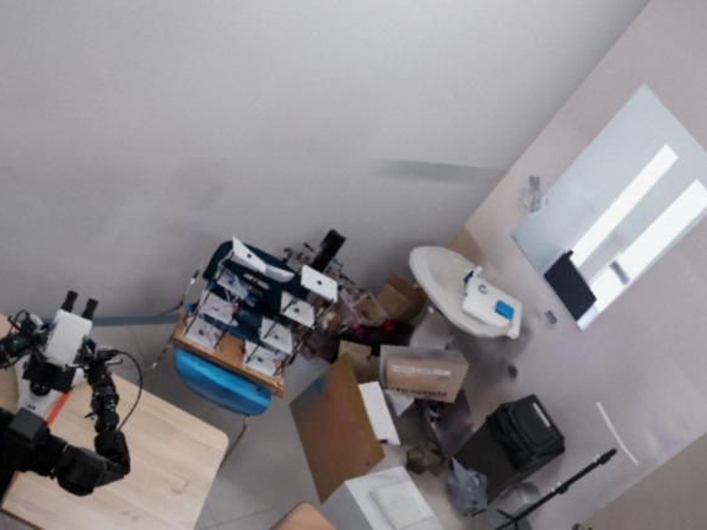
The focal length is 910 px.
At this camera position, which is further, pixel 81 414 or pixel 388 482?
pixel 388 482

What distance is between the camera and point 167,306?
13.583ft

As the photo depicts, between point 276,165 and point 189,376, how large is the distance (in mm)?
914

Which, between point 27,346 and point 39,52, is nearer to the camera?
point 27,346

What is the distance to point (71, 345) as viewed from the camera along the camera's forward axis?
256.0 centimetres

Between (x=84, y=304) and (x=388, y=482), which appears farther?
(x=84, y=304)

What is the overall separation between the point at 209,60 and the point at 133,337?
153.2 centimetres

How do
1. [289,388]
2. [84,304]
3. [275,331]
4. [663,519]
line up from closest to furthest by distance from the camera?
[663,519] → [275,331] → [84,304] → [289,388]

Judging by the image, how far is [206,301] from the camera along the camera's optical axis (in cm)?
355.6

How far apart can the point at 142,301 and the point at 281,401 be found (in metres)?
0.81

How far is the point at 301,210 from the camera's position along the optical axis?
13.034 feet

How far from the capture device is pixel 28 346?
2475 mm

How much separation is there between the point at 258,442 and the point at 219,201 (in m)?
1.12

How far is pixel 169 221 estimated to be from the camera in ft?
12.02

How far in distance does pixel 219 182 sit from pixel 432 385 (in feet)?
4.53

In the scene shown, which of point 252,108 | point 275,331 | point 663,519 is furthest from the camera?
point 275,331

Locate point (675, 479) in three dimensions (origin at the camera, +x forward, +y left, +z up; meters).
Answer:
(3.019, -1.057, -0.703)

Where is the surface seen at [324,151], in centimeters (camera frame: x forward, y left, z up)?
(371.4, 11.8, 46.5)

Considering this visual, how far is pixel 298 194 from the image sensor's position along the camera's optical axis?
387.4cm

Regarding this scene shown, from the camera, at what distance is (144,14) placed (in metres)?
2.81

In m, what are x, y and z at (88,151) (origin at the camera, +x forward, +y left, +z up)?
(3.173, 0.935, 0.401)

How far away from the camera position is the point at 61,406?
279.8 centimetres

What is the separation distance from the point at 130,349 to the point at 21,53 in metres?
1.66
